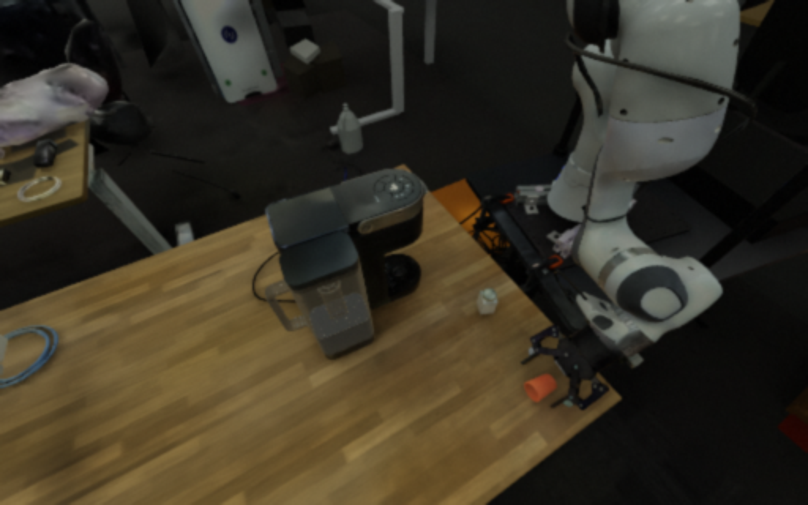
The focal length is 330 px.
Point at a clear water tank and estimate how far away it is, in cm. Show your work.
Position in the image: (332, 308)
Endpoints: (281, 322), (369, 304)
Span in the image = √((369 - 281)² + (322 - 304)²) = 90 px
True span ≈ 16.3 cm
Distance from the camera = focal length · true span / span in the image = 330 · 16.3 / 90 = 59.8 cm
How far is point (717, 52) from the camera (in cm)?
31.7
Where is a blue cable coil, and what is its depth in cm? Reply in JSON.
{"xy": [40, 363], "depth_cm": 74.6}
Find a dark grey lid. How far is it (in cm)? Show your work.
Position in the image: (302, 261)
Endpoints: (282, 273), (355, 246)
Span in the image = √((355 - 282)² + (273 - 246)²) = 78 px
True span ≈ 12.0 cm
Distance from the camera = focal length · true span / span in the image = 330 · 12.0 / 78 = 50.8 cm
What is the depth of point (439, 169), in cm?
233.5
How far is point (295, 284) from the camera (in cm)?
50.3
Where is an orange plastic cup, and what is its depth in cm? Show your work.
Position in the image: (540, 384)
Endpoints: (527, 394), (555, 380)
Span in the image = √((555 - 527)² + (394 - 380)²) = 31 px
True span ≈ 6.3 cm
Distance from the camera = focal length · true span / span in the image = 330 · 6.3 / 31 = 67.1 cm
